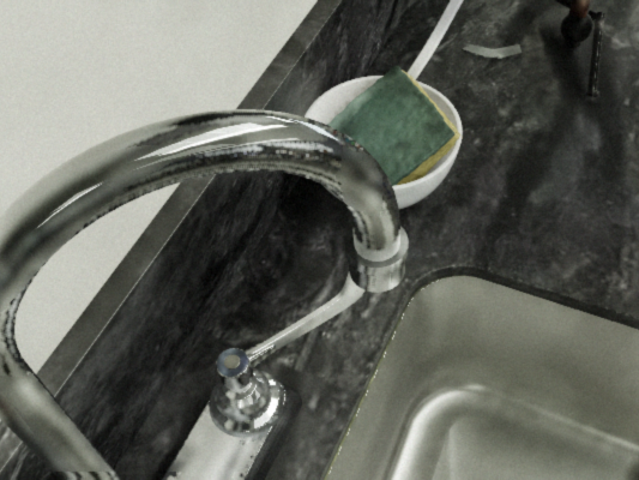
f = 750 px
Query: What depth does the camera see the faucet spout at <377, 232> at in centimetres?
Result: 25.8
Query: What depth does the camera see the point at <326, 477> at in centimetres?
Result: 45.5
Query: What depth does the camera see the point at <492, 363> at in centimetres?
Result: 60.0
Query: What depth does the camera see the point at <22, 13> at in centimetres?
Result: 30.3
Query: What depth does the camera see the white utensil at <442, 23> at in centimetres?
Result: 56.3
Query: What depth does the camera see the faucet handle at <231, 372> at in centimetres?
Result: 41.5
